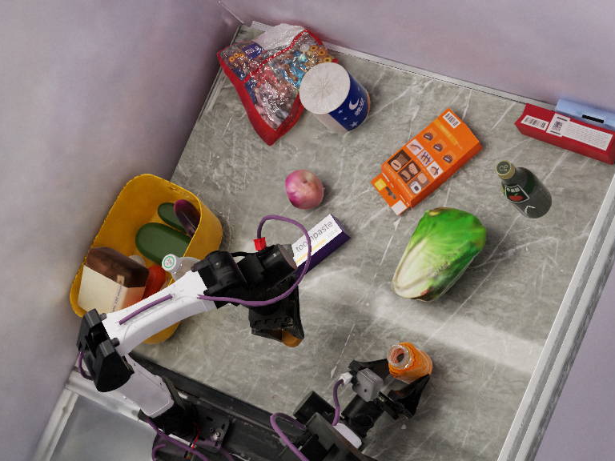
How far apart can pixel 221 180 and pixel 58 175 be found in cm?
35.3

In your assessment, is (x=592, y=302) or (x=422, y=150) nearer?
(x=592, y=302)

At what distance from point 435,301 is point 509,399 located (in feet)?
0.772

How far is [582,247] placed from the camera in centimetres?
258.0

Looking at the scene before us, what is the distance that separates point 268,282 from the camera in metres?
2.484

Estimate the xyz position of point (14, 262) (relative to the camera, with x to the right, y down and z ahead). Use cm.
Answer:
(-54.6, 6.1, 272.8)

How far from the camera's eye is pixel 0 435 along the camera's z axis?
284.1 cm

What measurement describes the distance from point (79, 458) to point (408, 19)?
3.547 ft

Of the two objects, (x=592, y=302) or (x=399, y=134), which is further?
(x=399, y=134)

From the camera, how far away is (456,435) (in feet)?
8.445

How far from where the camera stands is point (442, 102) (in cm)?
278.9

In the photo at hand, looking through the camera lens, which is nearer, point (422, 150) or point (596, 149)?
point (596, 149)

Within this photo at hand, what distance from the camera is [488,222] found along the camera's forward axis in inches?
105.18

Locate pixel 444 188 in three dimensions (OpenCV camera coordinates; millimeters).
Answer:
(254, -78, 2732)

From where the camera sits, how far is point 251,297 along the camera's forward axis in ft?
8.170

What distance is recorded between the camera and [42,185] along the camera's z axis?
2730mm

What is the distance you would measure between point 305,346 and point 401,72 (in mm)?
565
